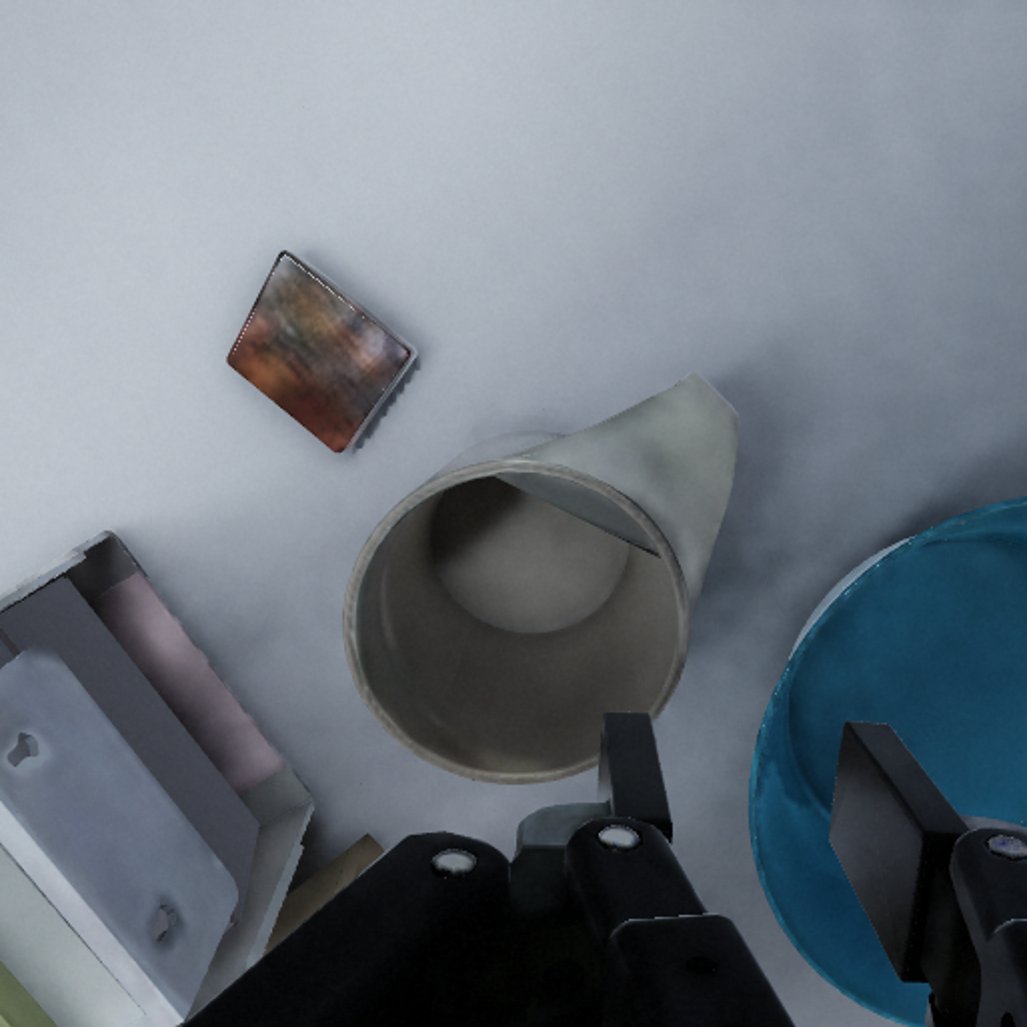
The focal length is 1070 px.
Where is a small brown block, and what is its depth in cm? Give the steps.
Pixel: (343, 359)
Endpoints: (254, 302), (382, 406)
Size in the image = √((382 − 254)² + (406 − 302)²) = 165 px
Physical size ≈ 4.7 cm
Depth = focal length × physical size ÷ size in the image = 1070 × 4.7 ÷ 165 = 30.5 cm
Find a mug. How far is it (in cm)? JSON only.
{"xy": [591, 607], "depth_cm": 35.9}
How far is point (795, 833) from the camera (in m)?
0.35
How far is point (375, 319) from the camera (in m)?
0.33
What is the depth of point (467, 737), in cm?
27.8
